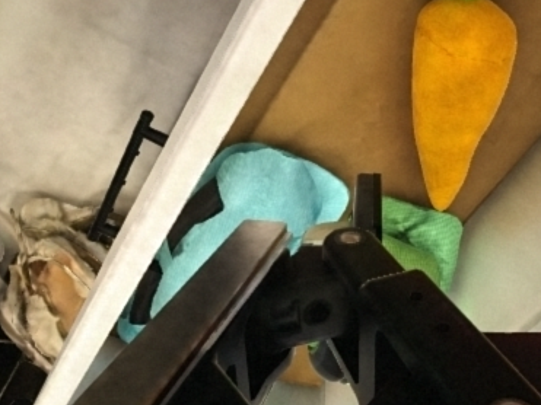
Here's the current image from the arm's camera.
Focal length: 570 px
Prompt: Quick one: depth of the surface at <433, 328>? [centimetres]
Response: Close to 9 centimetres.

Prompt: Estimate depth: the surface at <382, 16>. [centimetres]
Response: I'd estimate 22 centimetres.

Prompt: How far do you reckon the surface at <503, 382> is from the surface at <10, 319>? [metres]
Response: Straight line: 0.96 metres.

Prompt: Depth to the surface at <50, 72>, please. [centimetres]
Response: About 81 centimetres from the camera.

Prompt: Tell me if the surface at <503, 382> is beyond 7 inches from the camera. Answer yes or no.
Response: no

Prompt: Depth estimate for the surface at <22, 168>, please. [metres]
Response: Depth: 0.92 metres.

